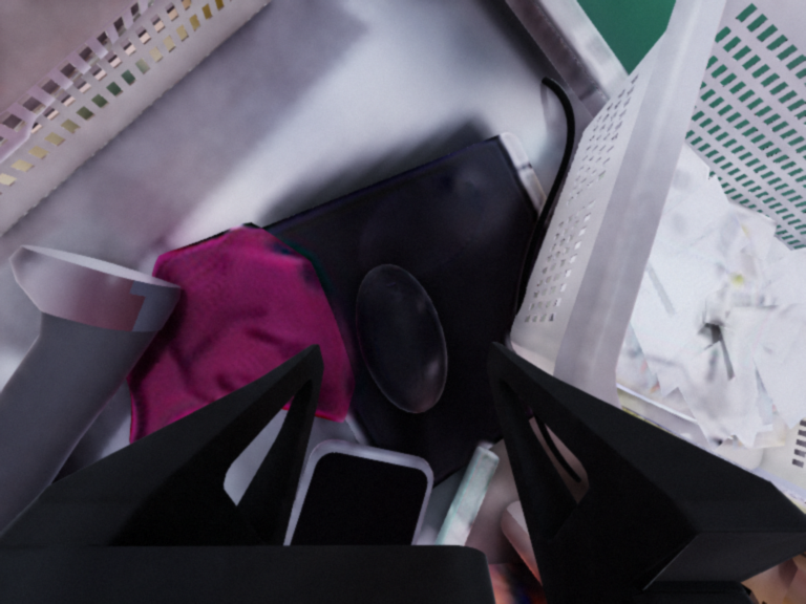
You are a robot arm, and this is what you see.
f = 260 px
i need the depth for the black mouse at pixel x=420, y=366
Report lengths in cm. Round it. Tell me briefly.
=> Around 17 cm.
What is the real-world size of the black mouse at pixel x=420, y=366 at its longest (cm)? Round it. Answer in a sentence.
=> I make the black mouse at pixel x=420, y=366 about 10 cm.
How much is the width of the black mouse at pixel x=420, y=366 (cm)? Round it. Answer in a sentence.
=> That'd be about 6 cm.
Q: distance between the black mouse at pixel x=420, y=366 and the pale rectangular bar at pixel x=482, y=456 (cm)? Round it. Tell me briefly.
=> Approximately 10 cm.
